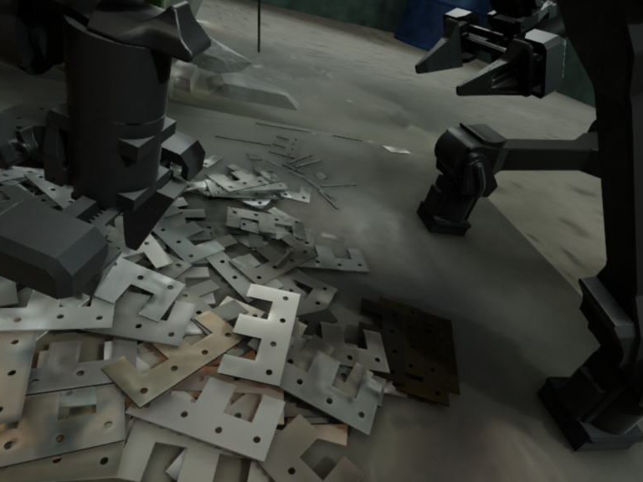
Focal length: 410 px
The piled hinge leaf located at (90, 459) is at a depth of 26 cm.
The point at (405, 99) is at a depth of 140 cm.
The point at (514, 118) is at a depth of 158 cm.
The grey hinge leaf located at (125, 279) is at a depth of 36 cm.
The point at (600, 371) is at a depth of 35 cm.
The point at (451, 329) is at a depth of 46 cm.
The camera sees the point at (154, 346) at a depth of 33 cm.
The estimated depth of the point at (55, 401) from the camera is 28 cm.
